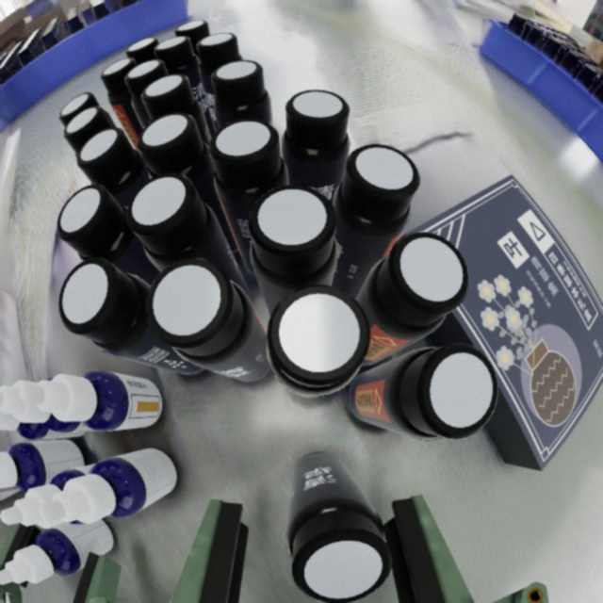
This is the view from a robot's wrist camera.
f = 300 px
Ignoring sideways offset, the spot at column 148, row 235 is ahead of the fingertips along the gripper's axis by 21 millimetres.
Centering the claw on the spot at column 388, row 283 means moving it 20 millimetres right and 88 millimetres up.
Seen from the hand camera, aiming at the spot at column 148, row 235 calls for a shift up.
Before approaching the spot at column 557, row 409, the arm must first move 154 millimetres right and 5 millimetres up.
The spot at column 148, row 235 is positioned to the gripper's left.
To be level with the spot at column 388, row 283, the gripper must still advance 14 millimetres.
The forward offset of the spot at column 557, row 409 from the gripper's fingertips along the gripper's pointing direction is 35 millimetres.
